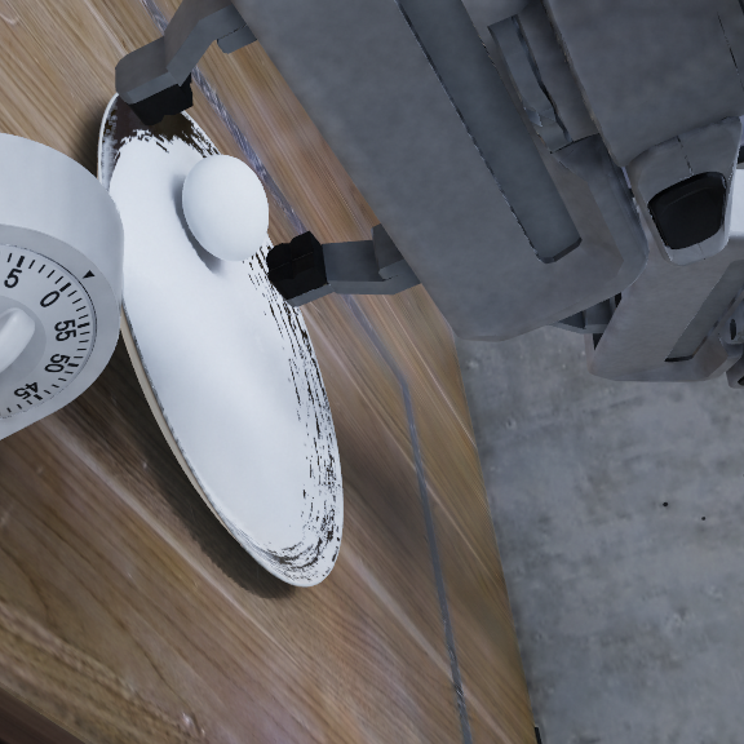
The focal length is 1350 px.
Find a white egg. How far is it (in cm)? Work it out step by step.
Location: (209, 204)
Edge pixels: (225, 155), (225, 260)
Span in the image = 260 - 155 = 105 px
Physical span ≈ 5.5 cm
Distance from the camera = focal length × physical span / span in the image = 1350 × 5.5 / 105 = 70.7 cm
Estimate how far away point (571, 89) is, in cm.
37.7
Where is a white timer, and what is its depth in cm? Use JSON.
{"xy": [17, 258], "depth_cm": 34.6}
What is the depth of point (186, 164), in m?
0.718
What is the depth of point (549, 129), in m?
0.389
